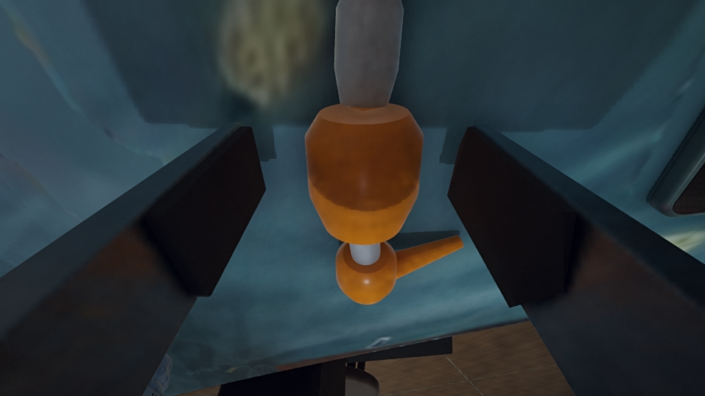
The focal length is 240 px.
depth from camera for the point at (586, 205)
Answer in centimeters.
3.9 cm

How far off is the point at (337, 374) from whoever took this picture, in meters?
0.361 m

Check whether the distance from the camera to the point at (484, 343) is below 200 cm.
Yes

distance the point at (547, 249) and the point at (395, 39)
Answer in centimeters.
5.1 cm

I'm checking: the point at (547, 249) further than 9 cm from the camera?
No

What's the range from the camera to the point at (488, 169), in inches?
2.3 in

